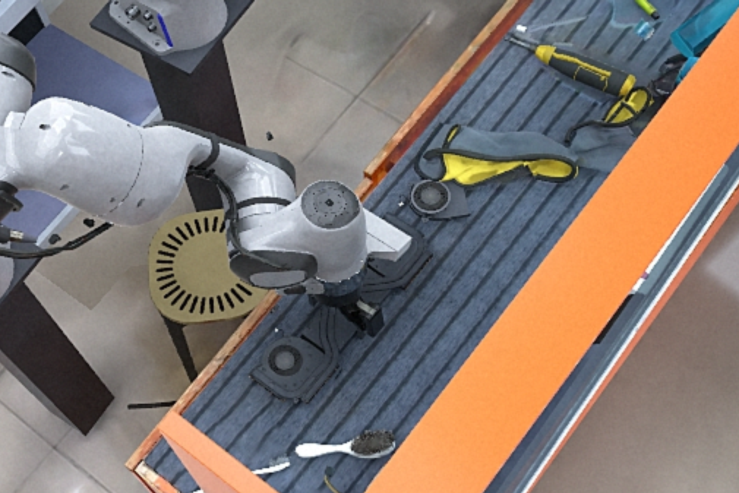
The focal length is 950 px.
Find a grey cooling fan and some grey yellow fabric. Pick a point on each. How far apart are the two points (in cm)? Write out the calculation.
Grey cooling fan: pixel (442, 204), depth: about 151.3 cm
Grey yellow fabric: pixel (452, 155), depth: about 153.9 cm
Difference across the image: about 8.4 cm
Depth difference = 153.9 - 151.3 = 2.6 cm
Total distance = sqrt(difference across the image^2 + depth difference^2) = sqrt(8.4^2 + 2.6^2) = 8.8 cm
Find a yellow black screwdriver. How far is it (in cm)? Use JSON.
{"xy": [621, 82], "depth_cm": 152.6}
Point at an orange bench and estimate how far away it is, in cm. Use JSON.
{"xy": [700, 130], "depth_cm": 70.9}
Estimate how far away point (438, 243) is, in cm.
149.4
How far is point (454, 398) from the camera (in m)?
0.650
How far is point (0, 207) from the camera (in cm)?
98.2
